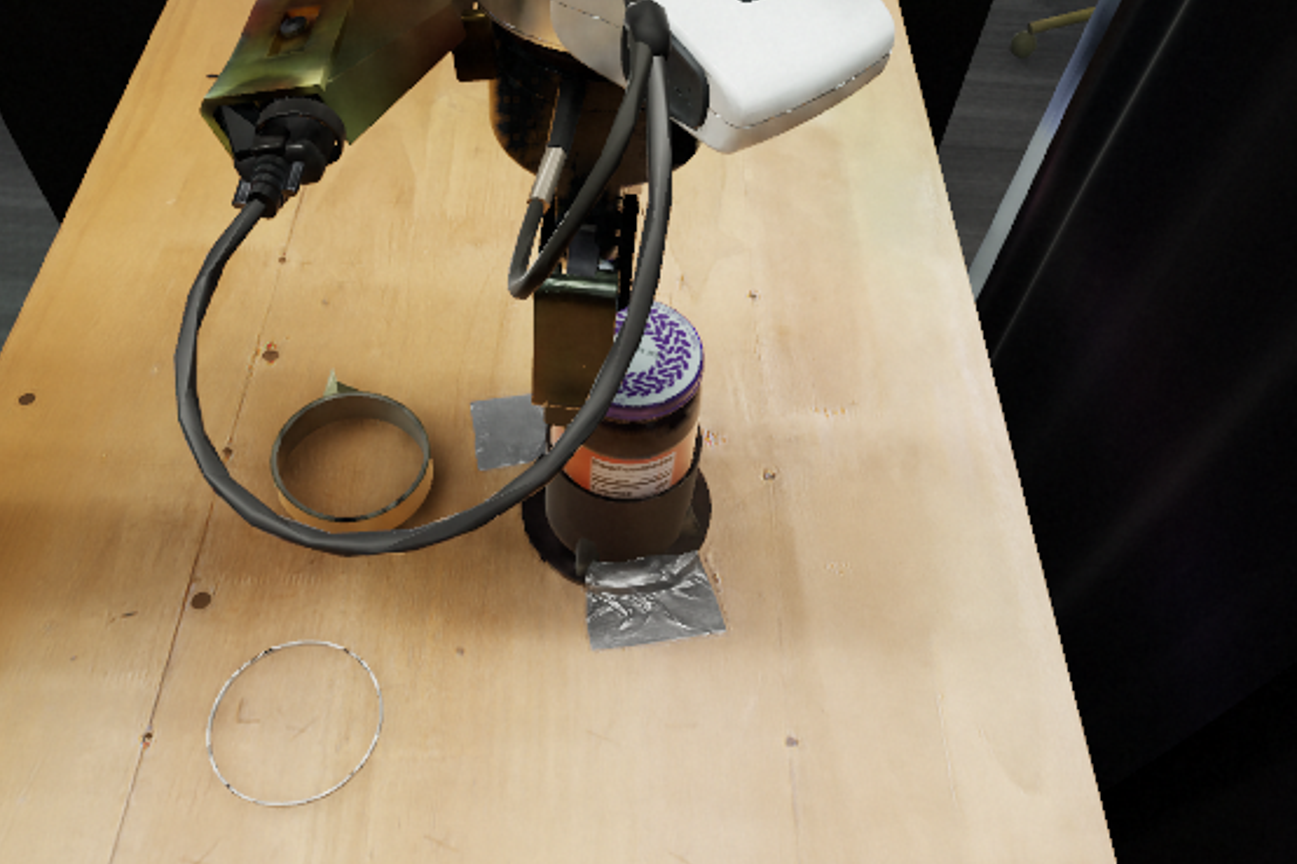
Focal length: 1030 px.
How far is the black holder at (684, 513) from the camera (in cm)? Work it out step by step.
Actual size ≈ 10.3 cm
Edges: (531, 543), (706, 483)
Apparent size = √((706 − 531)² + (543 − 483)²) = 185 px
Distance from the camera = focal length × actual size / apparent size = 1030 × 10.3 / 185 = 57.3 cm
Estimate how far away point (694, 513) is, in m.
0.564
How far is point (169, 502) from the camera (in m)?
0.547
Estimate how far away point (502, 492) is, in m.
0.200
